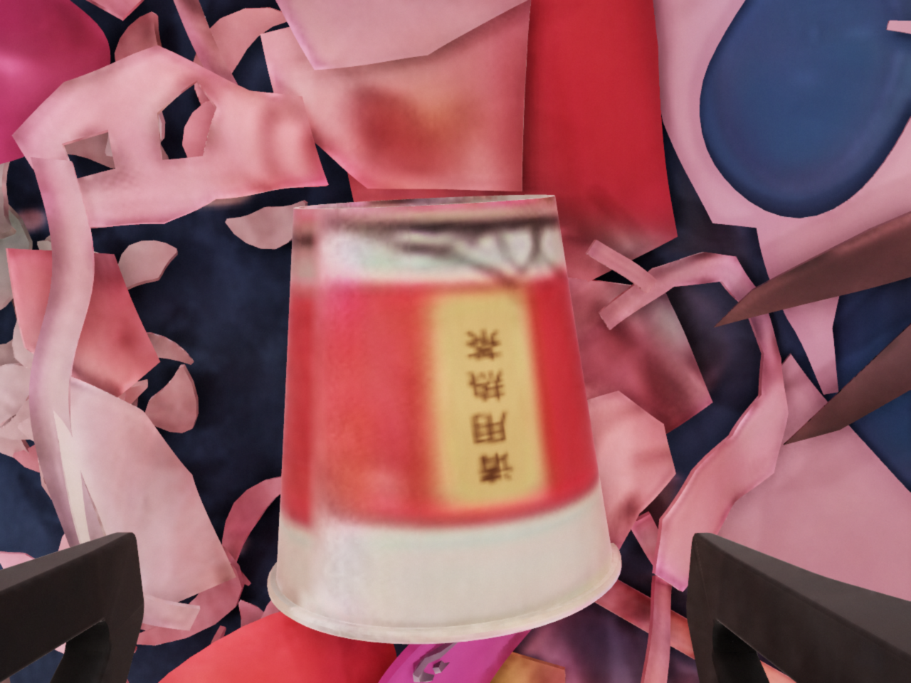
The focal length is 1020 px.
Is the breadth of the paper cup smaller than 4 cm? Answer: no
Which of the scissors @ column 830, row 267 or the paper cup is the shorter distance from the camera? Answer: That's the paper cup.
